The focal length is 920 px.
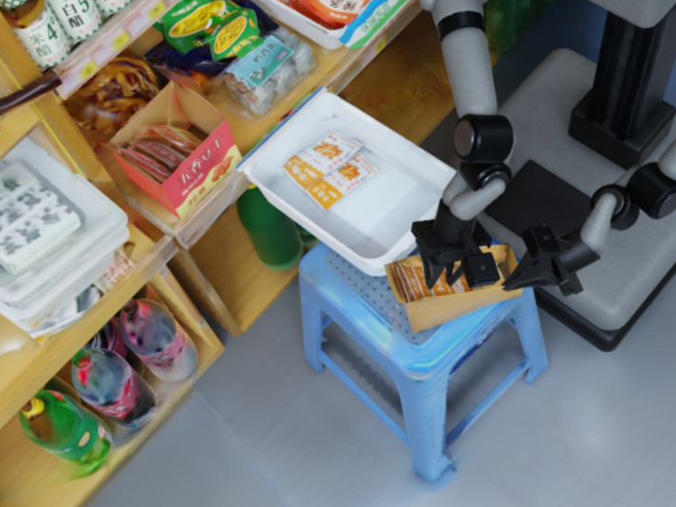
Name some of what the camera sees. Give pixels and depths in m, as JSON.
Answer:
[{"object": "light blue plastic stool", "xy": [417, 382], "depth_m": 1.409}, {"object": "white patterned block", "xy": [32, 225], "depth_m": 1.440}, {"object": "green soda bottle", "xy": [48, 415], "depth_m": 1.621}, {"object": "white plastic tray", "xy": [365, 218], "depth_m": 1.526}, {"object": "white display tray", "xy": [368, 18], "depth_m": 1.600}]

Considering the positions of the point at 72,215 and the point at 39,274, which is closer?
the point at 39,274

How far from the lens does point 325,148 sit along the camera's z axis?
160.5 centimetres

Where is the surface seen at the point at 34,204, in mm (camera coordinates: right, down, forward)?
(-486, -79, 1461)

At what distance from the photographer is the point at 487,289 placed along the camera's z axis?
4.483 ft

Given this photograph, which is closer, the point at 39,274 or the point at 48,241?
the point at 39,274

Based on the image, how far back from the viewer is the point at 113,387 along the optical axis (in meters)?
1.669

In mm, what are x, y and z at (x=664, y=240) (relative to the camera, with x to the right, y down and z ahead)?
(613, -25, 1723)

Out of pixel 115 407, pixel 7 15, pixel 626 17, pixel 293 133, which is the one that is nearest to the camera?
pixel 7 15

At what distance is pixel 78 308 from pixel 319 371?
0.584 meters

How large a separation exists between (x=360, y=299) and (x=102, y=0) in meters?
0.597

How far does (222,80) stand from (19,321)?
544mm

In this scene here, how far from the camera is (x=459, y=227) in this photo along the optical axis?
126.9 cm

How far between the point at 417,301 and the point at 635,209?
33.5 cm

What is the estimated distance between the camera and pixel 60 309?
4.853ft

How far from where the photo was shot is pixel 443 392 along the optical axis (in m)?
1.490

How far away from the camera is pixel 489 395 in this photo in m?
1.716

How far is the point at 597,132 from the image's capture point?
5.782ft
